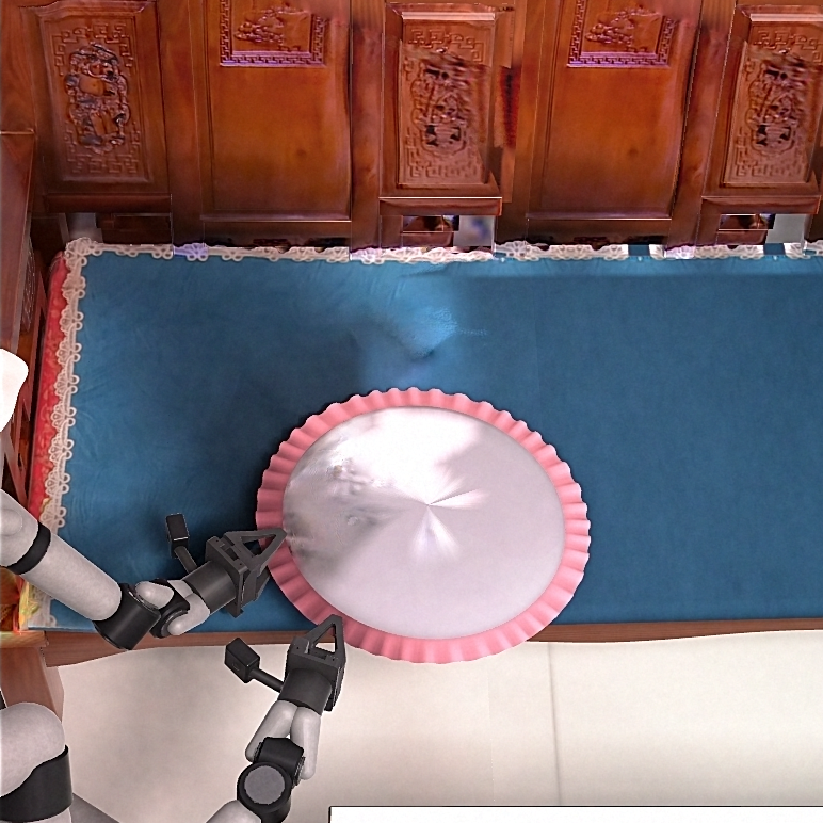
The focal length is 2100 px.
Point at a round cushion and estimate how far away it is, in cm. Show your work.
Position in the image: (424, 507)
Opposite edges: (256, 511), (590, 540)
Apparent size = sqrt((590 - 256)**2 + (540 - 511)**2) = 335 px
Actual size ~ 43.8 cm
Depth = focal length * actual size / apparent size = 2100 * 43.8 / 335 = 274.6 cm
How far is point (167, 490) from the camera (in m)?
2.782
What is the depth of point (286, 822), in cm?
298.0
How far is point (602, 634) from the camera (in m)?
2.867
